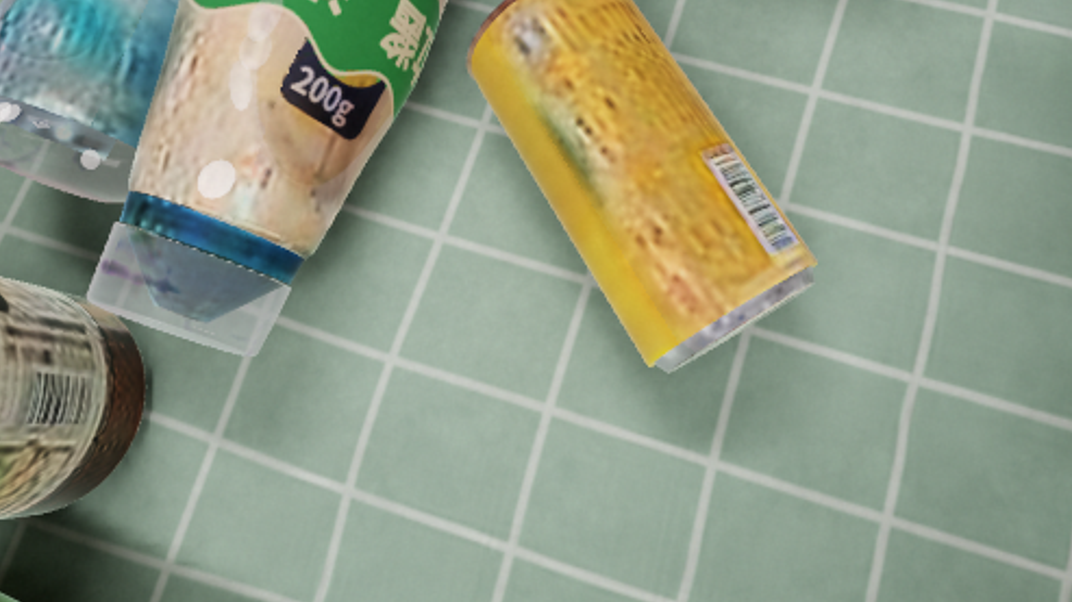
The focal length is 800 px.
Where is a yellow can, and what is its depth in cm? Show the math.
Pixel: (557, 96)
Endpoints: (552, 208), (710, 109)
Span in pixels = √((710 − 552)² + (208 − 109)²) = 186 px
Actual span ≈ 4.8 cm
Depth = focal length × actual span / span in pixels = 800 × 4.8 / 186 = 20.6 cm
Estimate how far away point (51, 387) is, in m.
0.20
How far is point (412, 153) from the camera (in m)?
0.25
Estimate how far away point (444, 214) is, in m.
0.24
